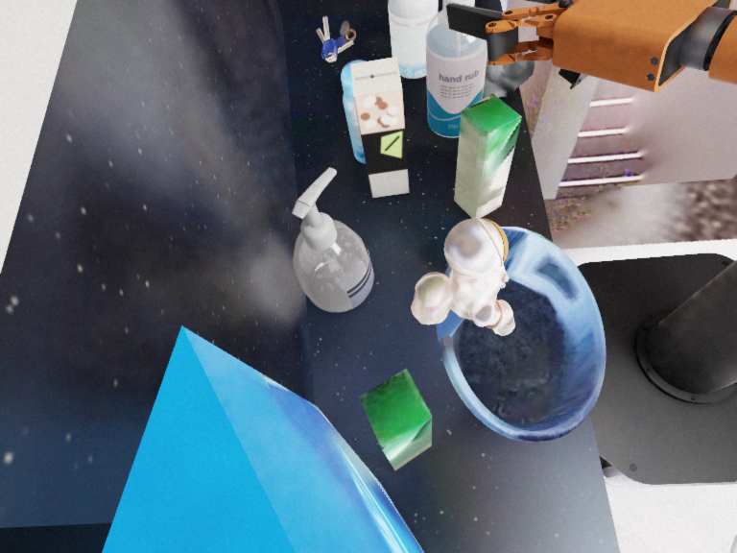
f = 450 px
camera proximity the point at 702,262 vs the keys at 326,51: The keys at 326,51.
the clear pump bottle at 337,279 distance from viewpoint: 439 millimetres.
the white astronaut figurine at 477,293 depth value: 272 millimetres.
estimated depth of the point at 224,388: 110 millimetres.
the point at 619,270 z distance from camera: 1022 millimetres.
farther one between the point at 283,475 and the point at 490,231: The point at 490,231.
